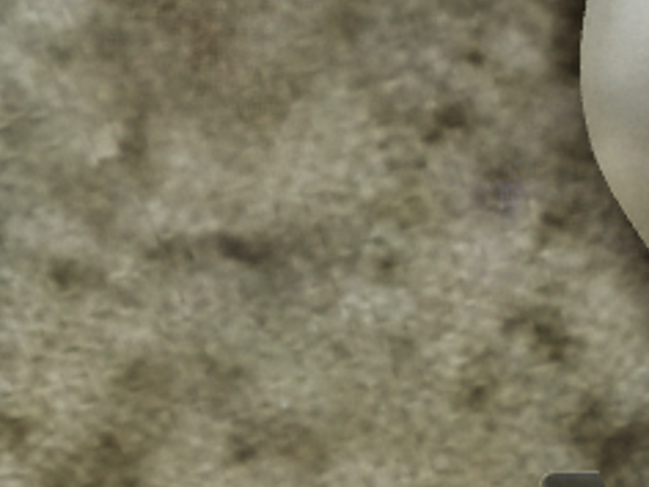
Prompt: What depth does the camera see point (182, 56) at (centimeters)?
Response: The depth is 16.7cm.

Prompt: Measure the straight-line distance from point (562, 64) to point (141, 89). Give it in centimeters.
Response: I get 4.7cm.

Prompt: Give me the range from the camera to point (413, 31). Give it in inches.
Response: I'd say 6.4in.

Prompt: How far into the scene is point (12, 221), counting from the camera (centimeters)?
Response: Around 17.7cm.

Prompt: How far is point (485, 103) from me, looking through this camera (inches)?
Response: Point (485, 103) sits about 6.5in away.

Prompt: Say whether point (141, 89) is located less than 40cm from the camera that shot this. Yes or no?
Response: yes

